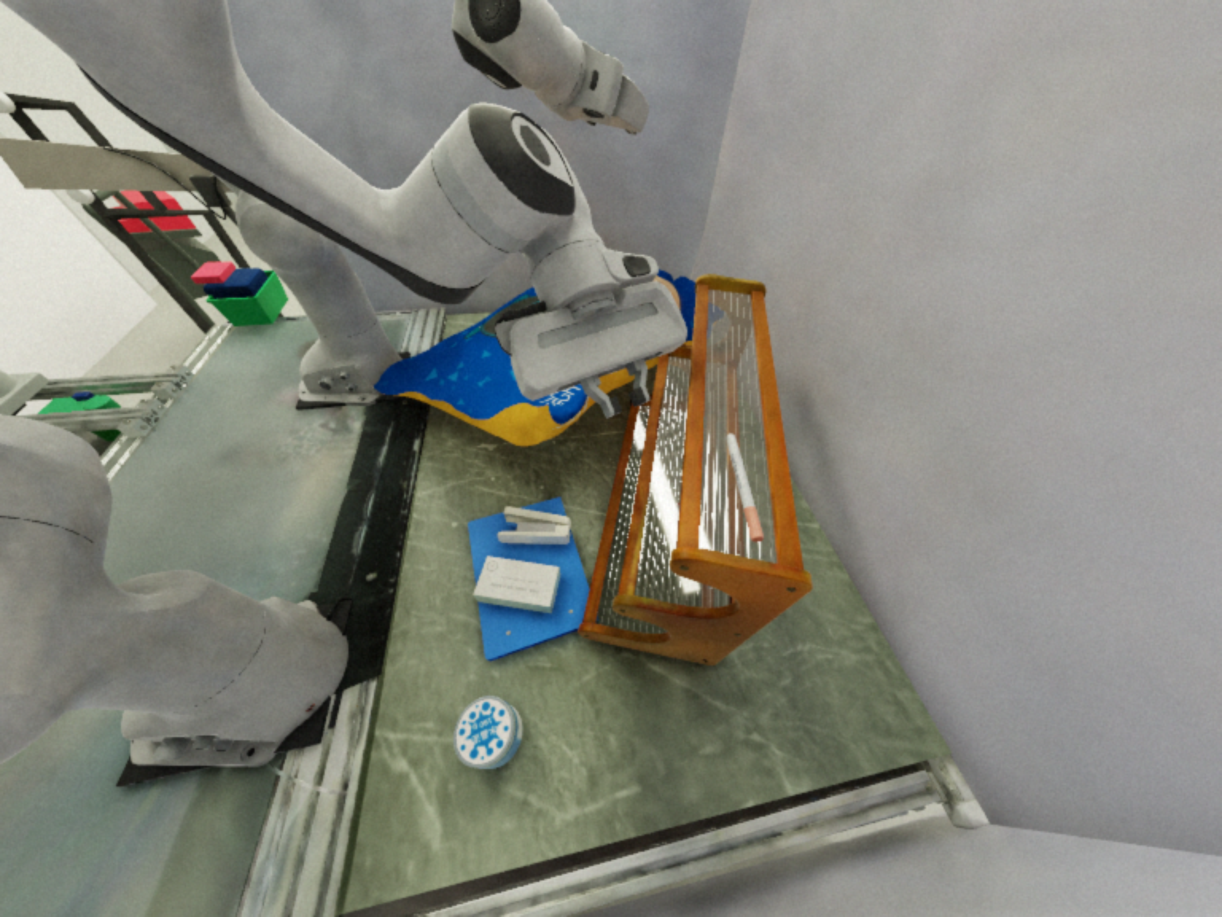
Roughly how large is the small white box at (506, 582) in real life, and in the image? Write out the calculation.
Real span ≈ 11.4 cm
Opposite edges: (479, 578), (556, 590)
Apparent span = √((556 − 479)² + (590 − 578)²) = 78 px
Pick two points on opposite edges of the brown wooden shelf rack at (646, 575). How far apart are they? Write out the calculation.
Real span ≈ 51.0 cm
Opposite edges: (684, 658), (765, 302)
Apparent span = √((765 − 684)² + (658 − 302)²) = 365 px
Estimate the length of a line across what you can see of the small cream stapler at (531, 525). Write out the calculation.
Real span ≈ 10.8 cm
Opposite edges: (507, 524), (571, 527)
Apparent span = √((571 − 507)² + (527 − 524)²) = 64 px
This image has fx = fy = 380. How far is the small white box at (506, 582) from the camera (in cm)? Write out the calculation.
Depth = focal length × real span ÷ apparent span = 380 × 11.4 ÷ 78 = 55.5 cm
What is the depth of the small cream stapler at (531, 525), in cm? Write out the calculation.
Depth = focal length × real span ÷ apparent span = 380 × 10.8 ÷ 64 = 64.1 cm
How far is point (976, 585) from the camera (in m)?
0.43
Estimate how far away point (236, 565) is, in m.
0.58
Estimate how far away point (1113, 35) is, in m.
0.29
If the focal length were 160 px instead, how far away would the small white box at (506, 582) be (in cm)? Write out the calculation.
Depth = focal length × real span ÷ apparent span = 160 × 11.4 ÷ 78 = 23.4 cm
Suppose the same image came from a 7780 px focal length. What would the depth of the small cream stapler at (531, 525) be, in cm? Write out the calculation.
Depth = focal length × real span ÷ apparent span = 7780 × 10.8 ÷ 64 = 1312.9 cm
